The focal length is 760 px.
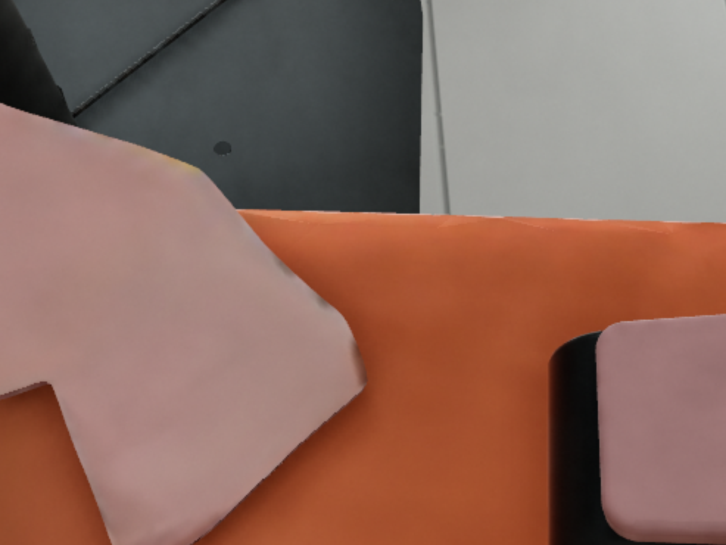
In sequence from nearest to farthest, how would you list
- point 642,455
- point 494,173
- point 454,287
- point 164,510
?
point 642,455 → point 164,510 → point 454,287 → point 494,173

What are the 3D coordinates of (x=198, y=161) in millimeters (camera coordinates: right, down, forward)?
(-123, -83, 568)

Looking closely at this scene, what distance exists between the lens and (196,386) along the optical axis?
112mm

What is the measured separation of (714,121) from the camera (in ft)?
3.607

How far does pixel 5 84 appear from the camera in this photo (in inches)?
10.52

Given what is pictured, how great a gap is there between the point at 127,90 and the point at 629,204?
705 mm

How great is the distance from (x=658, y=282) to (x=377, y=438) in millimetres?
54

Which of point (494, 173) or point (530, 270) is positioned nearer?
point (530, 270)

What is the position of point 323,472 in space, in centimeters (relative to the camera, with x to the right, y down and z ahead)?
(-0.6, 3.0, 11.3)

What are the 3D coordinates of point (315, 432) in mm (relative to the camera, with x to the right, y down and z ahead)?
(-7, 24, 115)

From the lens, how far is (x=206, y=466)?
0.108m

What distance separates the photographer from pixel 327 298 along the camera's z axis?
12.4 centimetres

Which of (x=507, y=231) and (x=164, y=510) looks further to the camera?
(x=507, y=231)

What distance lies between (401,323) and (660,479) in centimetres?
5.8

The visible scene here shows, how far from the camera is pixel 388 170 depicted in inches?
22.65

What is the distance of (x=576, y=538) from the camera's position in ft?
0.241

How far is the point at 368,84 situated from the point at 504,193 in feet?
1.548

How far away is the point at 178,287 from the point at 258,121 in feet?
1.584

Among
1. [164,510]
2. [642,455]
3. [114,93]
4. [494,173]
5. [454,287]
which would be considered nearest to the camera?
[642,455]

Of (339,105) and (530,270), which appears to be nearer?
(530,270)

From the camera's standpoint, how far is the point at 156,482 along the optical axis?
0.351ft

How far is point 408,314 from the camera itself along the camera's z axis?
0.405 ft

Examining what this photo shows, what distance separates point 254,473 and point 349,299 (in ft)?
0.105
